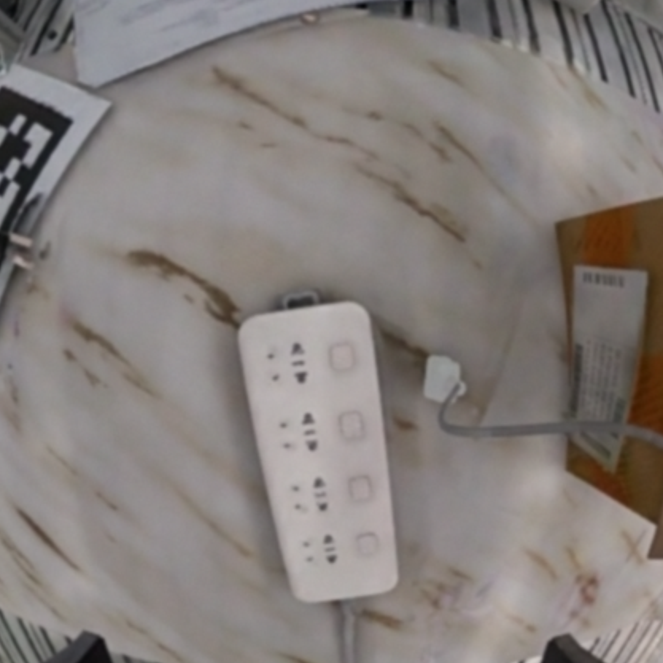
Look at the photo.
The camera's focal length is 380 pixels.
deeper object, the grey cord @ (x=465, y=430) vs the cardboard box @ (x=628, y=266):
The cardboard box.
the white power strip @ (x=310, y=345) camera range:
21.4 centimeters.
the white plug @ (x=436, y=390) distance from lens:
20.8 centimeters.
